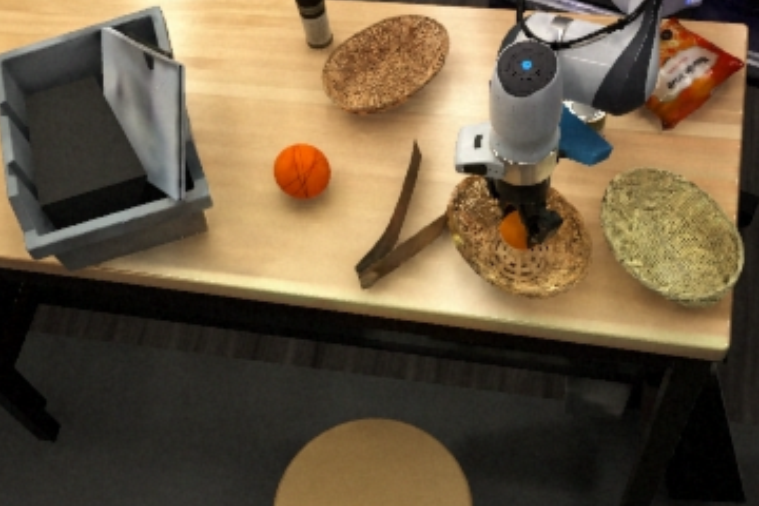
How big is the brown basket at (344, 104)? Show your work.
True size ≈ 22.9 cm
Edge pixels: (331, 100), (443, 25)
Size in pixels = √((443 − 331)² + (100 − 25)²) = 135 px
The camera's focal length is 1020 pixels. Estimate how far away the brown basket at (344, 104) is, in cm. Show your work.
Distance from the camera = focal length × true size / size in pixels = 1020 × 22.9 / 135 = 173.0 cm
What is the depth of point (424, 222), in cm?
156.0
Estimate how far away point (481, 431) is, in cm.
245.3
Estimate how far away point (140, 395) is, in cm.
263.0
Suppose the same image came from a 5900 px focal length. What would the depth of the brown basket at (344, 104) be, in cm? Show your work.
Distance from the camera = focal length × true size / size in pixels = 5900 × 22.9 / 135 = 1000.8 cm
